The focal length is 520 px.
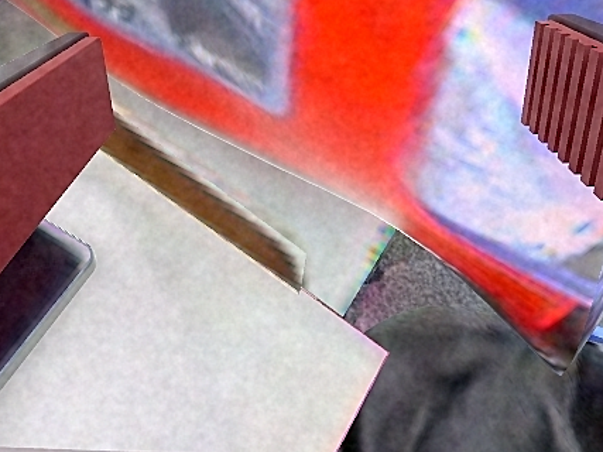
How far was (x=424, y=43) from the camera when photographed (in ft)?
0.609

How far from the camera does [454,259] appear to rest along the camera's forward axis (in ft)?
0.944

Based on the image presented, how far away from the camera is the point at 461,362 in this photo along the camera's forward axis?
0.719m

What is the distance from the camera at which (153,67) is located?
1.021 ft

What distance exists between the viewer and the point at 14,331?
280 mm

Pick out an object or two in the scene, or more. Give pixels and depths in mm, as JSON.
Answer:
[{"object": "brown strip", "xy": [271, 250], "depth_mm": 335}]

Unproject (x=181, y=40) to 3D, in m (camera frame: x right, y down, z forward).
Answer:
(-0.071, -0.111, 0.281)

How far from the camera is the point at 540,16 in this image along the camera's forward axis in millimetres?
160

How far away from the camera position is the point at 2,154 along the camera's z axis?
0.068 metres

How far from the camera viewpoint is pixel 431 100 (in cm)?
20.2

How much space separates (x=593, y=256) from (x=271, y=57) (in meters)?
0.158

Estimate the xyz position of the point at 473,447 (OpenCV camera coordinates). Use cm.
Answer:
(18.0, 22.1, 65.4)
